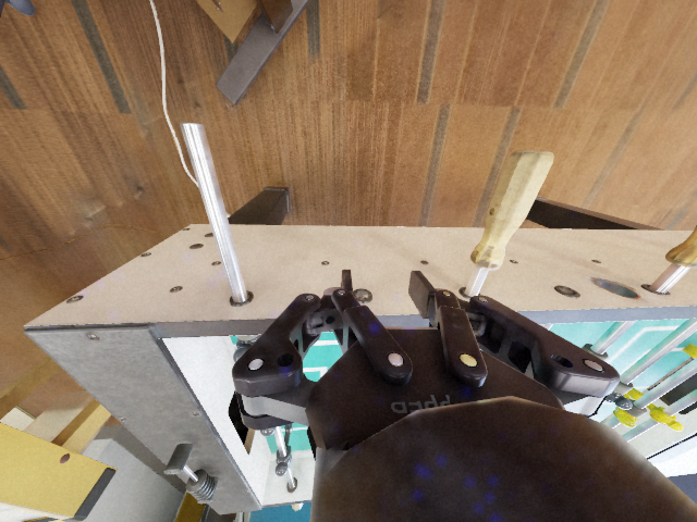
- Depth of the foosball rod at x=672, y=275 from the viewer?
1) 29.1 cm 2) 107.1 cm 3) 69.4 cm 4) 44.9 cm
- 1
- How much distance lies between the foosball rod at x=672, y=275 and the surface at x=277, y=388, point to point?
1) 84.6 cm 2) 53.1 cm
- 2
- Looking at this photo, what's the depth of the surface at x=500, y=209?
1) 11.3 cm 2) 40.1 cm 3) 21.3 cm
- 3
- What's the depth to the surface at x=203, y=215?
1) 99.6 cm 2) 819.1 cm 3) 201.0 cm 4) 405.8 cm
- 1
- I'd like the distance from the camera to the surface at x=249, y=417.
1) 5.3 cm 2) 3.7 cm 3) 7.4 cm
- 3
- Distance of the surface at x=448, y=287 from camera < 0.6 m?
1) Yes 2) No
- 1
